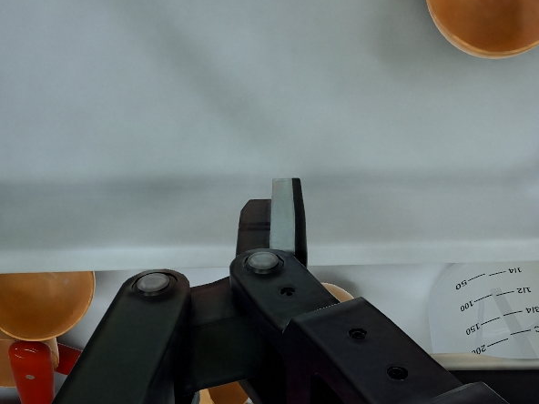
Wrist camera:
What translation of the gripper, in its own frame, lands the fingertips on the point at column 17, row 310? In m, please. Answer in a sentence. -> My fingers reach the point at column 17, row 310 once I move 0.149 meters left, 0.094 meters down and 0.088 meters forward.
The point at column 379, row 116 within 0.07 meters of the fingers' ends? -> nope
